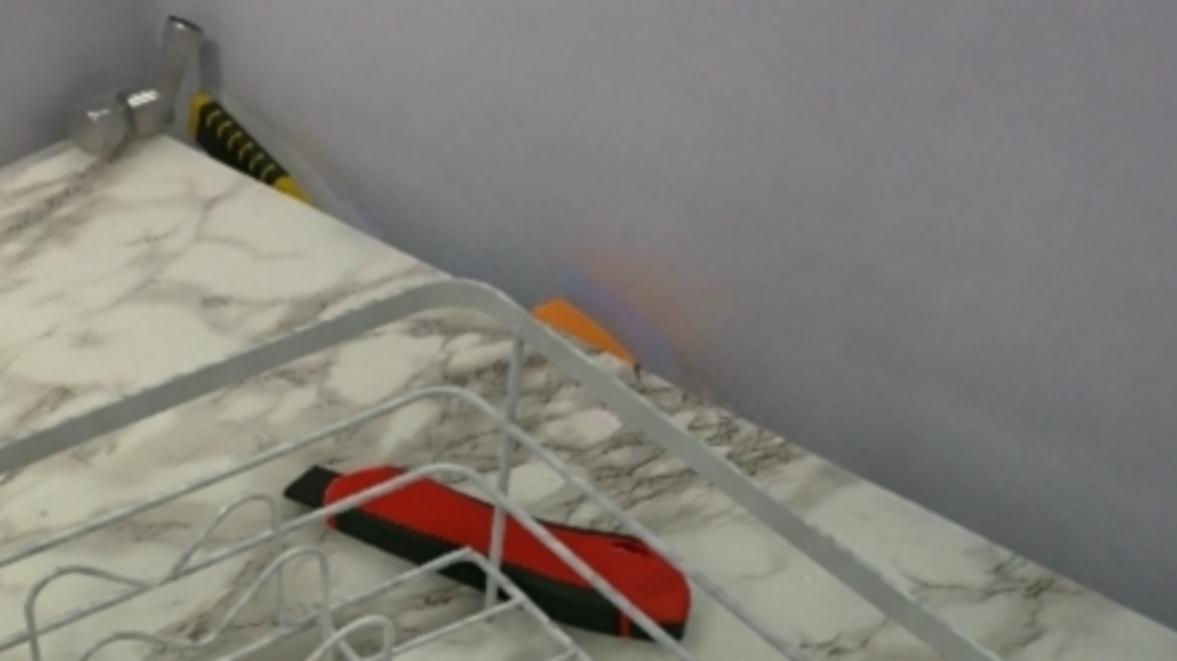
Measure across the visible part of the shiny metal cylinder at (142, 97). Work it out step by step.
Physical span ~ 8.4 cm
Opposite edges: (87, 152), (204, 36)
Apparent span = sqrt((204 - 87)**2 + (152 - 36)**2) = 165 px
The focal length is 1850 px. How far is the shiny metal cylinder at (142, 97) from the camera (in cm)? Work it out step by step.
Depth = focal length * physical span / apparent span = 1850 * 8.4 / 165 = 94.2 cm
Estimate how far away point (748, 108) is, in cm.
70.5
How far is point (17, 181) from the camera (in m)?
0.930
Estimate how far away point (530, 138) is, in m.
0.807
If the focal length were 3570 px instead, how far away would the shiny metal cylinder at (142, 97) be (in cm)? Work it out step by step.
Depth = focal length * physical span / apparent span = 3570 * 8.4 / 165 = 181.7 cm
